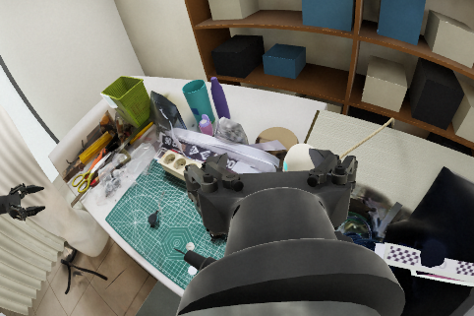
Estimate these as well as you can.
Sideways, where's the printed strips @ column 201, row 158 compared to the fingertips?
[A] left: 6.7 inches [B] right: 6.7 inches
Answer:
[A] left: 6.7 inches
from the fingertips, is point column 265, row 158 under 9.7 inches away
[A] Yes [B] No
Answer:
[B] No
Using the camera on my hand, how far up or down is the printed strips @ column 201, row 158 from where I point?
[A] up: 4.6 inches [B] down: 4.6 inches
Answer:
[B] down: 4.6 inches
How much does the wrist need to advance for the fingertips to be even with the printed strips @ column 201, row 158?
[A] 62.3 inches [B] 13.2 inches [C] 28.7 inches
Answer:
[B] 13.2 inches
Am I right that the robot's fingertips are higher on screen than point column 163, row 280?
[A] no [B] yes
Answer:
[B] yes
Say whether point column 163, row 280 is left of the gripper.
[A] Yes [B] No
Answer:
[A] Yes
